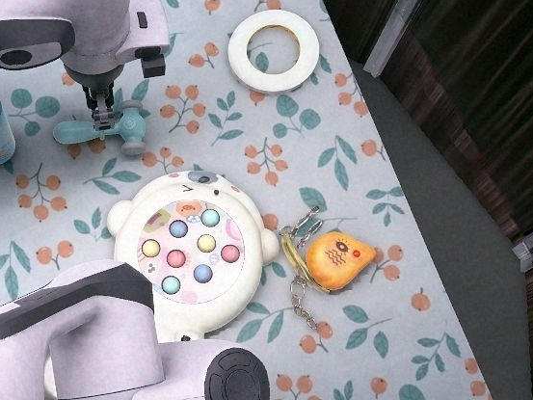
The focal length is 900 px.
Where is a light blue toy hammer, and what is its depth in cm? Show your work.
Pixel: (134, 131)
Opposite edges: (55, 138), (145, 125)
Span in pixels = √((145 - 55)² + (138 - 125)²) = 91 px
Real span ≈ 12.6 cm
Distance = focal length · real span / span in pixels = 900 · 12.6 / 91 = 124.6 cm
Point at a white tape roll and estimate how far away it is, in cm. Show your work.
Pixel: (238, 70)
Opposite edges: (227, 52), (318, 52)
Span in pixels = 318 - 227 = 91 px
Real span ≈ 13.2 cm
Distance = focal length · real span / span in pixels = 900 · 13.2 / 91 = 130.5 cm
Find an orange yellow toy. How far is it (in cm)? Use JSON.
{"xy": [333, 249], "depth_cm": 119.0}
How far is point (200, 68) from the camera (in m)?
1.31
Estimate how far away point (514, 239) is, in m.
1.97
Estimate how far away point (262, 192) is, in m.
1.25
